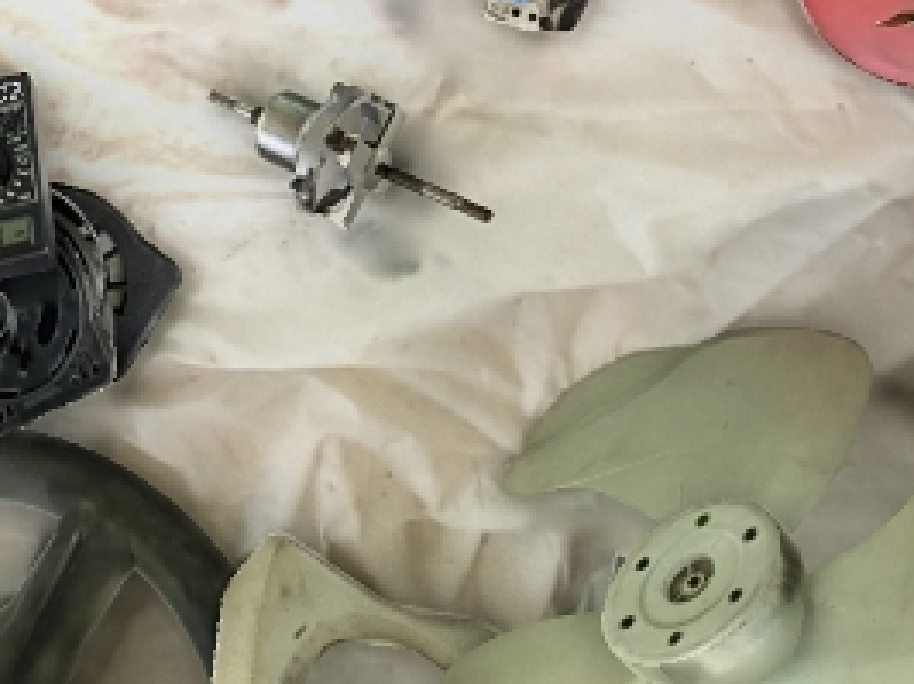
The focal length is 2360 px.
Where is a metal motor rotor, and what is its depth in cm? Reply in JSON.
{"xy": [300, 149], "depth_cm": 136.4}
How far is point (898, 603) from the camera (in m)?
1.197
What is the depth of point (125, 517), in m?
1.385
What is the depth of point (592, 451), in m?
1.381
